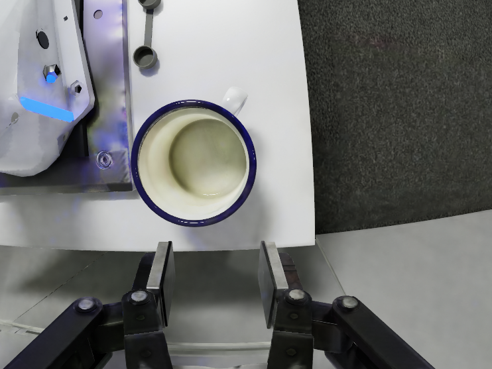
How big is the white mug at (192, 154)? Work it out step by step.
Physical size ≈ 9.2 cm
Endpoints: (185, 99), (202, 226)
Size in pixels = √((202 − 185)² + (226 − 99)²) = 128 px
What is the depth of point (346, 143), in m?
1.017
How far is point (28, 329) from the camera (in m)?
0.504
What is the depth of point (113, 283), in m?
0.701
